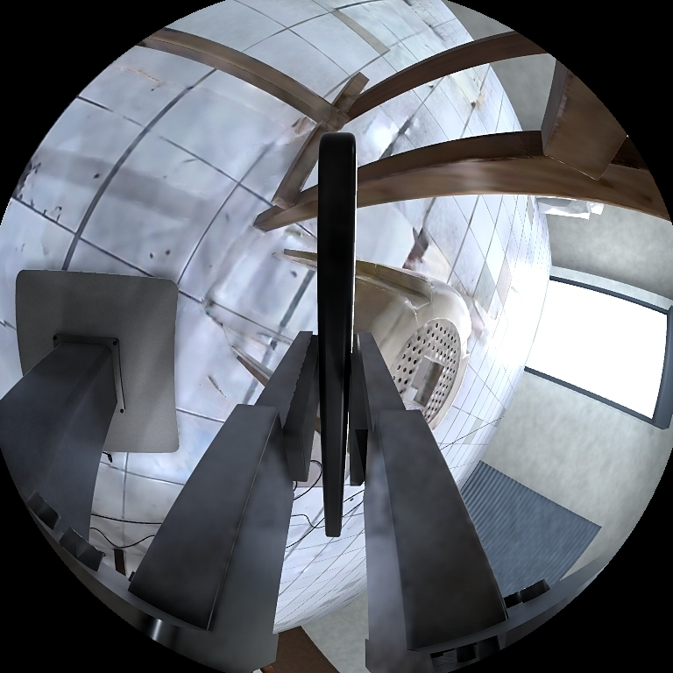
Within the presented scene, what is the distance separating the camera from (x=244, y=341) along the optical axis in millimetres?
628

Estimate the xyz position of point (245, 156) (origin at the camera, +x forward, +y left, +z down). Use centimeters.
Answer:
(47.7, 23.3, -46.2)

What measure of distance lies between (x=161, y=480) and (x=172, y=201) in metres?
0.822

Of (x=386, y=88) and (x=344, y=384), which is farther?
(x=386, y=88)

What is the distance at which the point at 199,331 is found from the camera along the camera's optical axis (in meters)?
0.551

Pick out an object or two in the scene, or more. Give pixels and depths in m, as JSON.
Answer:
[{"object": "phone", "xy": [332, 148], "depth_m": 0.040}]

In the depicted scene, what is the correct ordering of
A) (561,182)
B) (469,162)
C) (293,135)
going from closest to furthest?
(561,182) → (469,162) → (293,135)

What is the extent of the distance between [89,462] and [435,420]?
61.7 centimetres

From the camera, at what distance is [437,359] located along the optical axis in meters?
0.365

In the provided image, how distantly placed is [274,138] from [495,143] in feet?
2.042

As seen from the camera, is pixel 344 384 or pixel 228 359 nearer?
pixel 344 384

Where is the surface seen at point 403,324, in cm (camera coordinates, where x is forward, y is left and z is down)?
(28.7, -8.1, -1.4)

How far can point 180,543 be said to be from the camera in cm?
1.3

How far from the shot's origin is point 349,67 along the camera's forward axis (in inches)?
19.50

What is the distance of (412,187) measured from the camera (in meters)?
0.196

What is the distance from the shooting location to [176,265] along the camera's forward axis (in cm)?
47.6

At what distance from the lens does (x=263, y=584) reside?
1.8cm

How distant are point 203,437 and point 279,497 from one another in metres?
0.764
